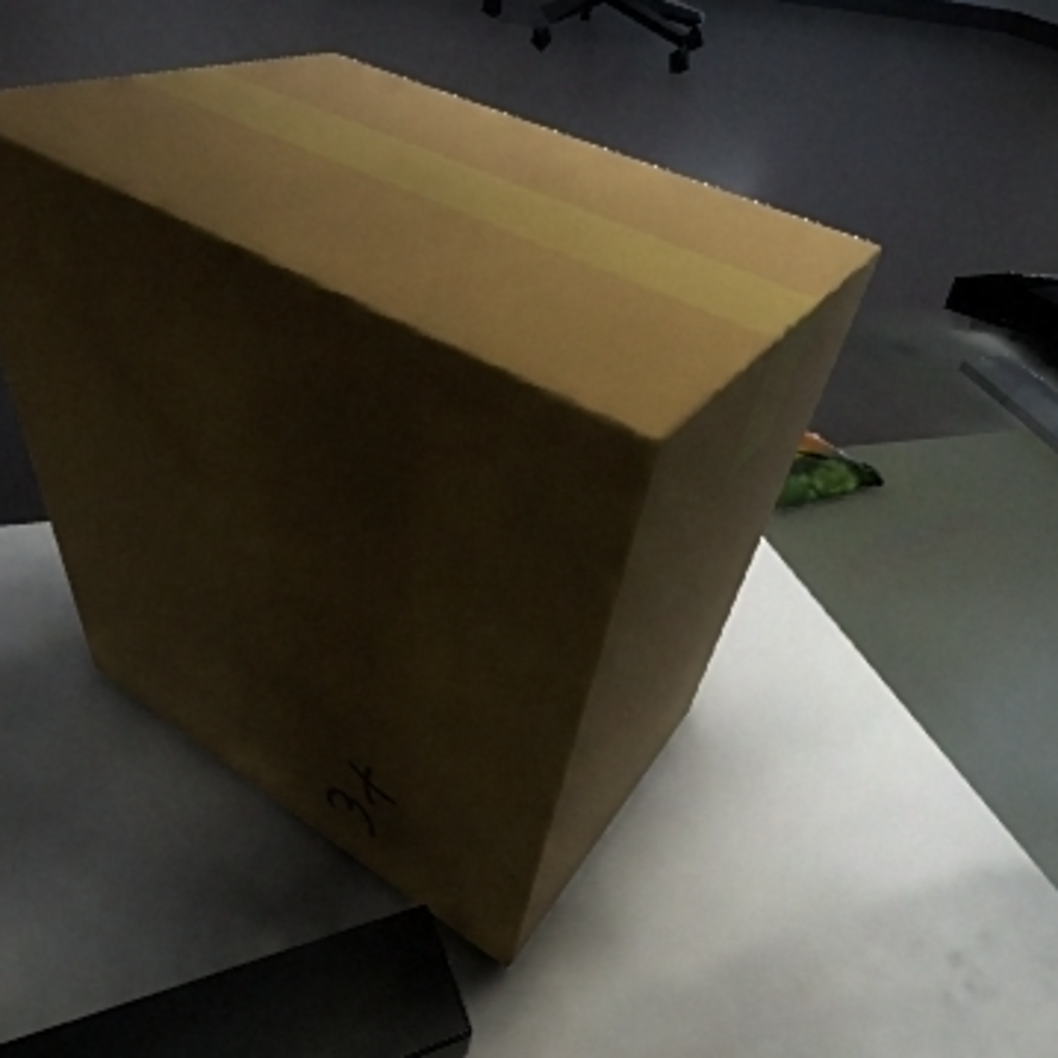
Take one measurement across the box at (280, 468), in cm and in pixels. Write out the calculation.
Physical size ≈ 37.8 cm
Opposite edges: (173, 724), (439, 90)
Size in pixels = √((439 - 173)² + (724 - 90)²) = 688 px
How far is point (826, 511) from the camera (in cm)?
82.5
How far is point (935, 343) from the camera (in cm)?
117.5
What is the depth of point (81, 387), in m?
0.38
